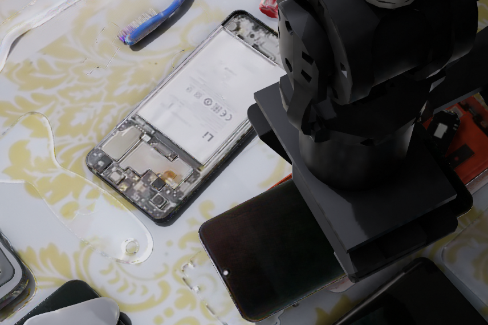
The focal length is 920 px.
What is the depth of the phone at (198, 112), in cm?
68.0
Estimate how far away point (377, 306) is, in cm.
58.2
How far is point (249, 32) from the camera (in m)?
0.673
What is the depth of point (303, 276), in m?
0.557
